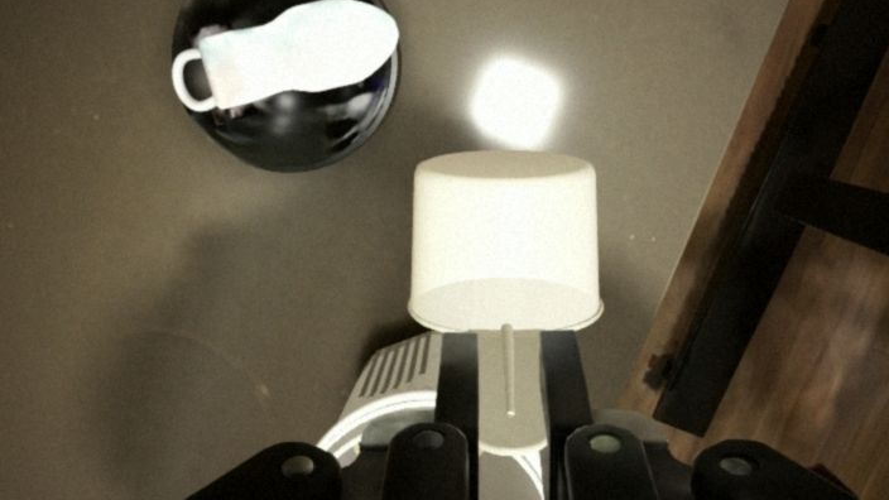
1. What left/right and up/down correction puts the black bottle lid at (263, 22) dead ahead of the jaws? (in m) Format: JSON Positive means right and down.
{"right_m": -0.093, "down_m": -0.050}
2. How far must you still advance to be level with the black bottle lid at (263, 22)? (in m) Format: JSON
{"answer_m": 0.199}
